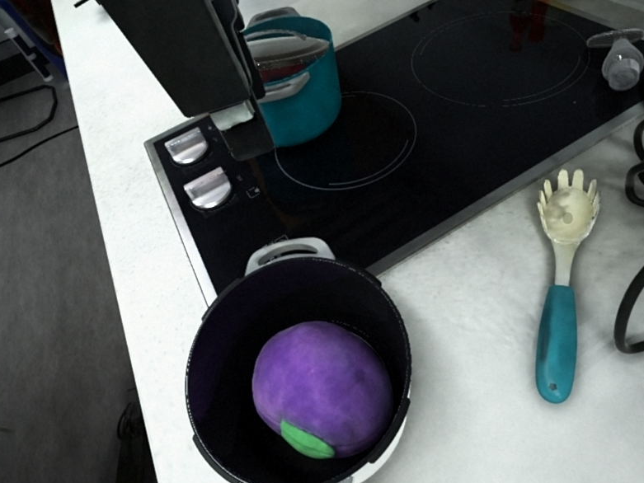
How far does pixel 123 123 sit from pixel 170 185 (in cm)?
16.2

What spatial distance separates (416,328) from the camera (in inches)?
10.80

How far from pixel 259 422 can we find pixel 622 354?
0.226 metres

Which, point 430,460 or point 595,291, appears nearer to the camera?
point 430,460

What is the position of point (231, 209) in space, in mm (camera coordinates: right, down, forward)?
(-84, -30, 364)

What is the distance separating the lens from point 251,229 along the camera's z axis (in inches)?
13.63

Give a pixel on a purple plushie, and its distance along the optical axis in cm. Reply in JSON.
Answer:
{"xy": [332, 417], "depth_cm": 19.8}

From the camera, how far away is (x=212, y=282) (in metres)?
0.323

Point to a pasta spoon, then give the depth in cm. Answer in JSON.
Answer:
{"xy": [555, 330], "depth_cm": 24.4}

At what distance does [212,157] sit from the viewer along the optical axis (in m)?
0.412

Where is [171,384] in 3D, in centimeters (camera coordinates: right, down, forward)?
(-10.8, 10.2, 28.6)

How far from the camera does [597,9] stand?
0.434m

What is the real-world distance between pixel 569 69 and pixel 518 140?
0.113 m

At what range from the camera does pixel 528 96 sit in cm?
37.1

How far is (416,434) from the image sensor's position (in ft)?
0.785

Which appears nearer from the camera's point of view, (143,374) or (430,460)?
(430,460)

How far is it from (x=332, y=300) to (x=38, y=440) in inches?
54.89

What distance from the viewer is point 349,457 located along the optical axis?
0.779 ft
